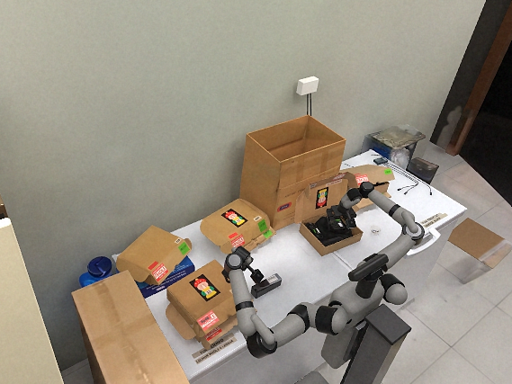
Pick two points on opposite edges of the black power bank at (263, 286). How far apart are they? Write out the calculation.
Actual span ~ 16.3 cm
Opposite edges: (251, 294), (281, 277)
Apparent span = sqrt((281 - 251)**2 + (294 - 277)**2) = 34 px
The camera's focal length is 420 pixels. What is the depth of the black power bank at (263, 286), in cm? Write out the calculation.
Depth = focal length * actual span / apparent span = 420 * 16.3 / 34 = 201.4 cm
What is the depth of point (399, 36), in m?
2.718
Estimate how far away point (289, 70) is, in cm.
230.1
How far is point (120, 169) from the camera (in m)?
1.998
